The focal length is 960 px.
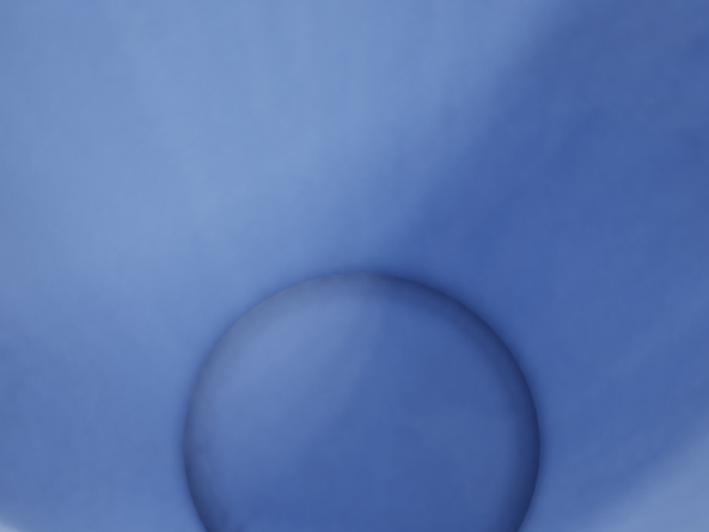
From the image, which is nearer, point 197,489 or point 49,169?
point 49,169

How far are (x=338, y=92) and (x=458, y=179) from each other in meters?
0.02

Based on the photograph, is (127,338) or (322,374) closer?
(127,338)

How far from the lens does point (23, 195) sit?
0.319ft

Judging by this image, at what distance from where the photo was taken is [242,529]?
140 millimetres

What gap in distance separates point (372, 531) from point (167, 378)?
0.04 meters

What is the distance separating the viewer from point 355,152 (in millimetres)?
134

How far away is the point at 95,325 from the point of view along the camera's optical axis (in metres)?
0.12

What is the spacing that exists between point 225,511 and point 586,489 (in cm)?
5.4

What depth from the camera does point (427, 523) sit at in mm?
140

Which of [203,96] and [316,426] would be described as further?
[316,426]

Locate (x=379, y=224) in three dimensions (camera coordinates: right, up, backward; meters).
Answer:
(0.004, 0.006, -0.147)

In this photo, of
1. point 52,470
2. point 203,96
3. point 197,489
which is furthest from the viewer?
point 197,489

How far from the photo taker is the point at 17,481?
0.07m

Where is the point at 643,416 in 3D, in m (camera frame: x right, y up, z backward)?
(0.032, -0.017, -0.107)

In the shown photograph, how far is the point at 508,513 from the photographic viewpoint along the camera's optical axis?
140 millimetres

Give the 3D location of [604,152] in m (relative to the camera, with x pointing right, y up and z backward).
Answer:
(0.029, 0.013, -0.112)

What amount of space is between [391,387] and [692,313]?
0.06 meters

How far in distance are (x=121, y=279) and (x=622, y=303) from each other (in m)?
0.06

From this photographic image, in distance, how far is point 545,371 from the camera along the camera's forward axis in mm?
142

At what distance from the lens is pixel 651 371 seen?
0.11 meters

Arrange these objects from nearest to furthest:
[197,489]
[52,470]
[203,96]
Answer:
[52,470] → [203,96] → [197,489]

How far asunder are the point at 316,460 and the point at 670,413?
2.39 inches
